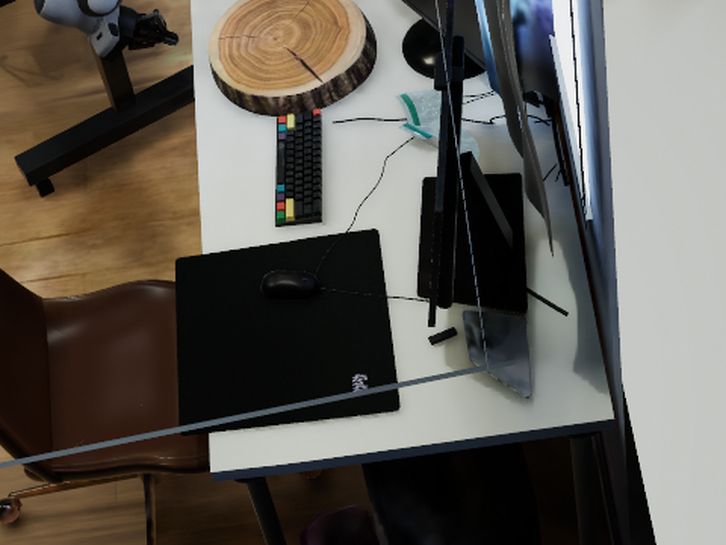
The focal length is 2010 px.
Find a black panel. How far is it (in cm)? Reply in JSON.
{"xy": [495, 286], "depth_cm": 388.3}
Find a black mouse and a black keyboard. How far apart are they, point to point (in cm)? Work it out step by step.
Black mouse: at (301, 285), depth: about 393.9 cm
Black keyboard: at (298, 194), depth: about 408.9 cm
Difference in the image plane: about 18.4 cm
Depth difference = 408.9 - 393.9 = 15.0 cm
Total distance = sqrt(difference in the image plane^2 + depth difference^2) = sqrt(18.4^2 + 15.0^2) = 23.7 cm
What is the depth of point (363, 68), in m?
4.267
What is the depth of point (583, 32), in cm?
320.8
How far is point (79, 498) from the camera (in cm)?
466.9
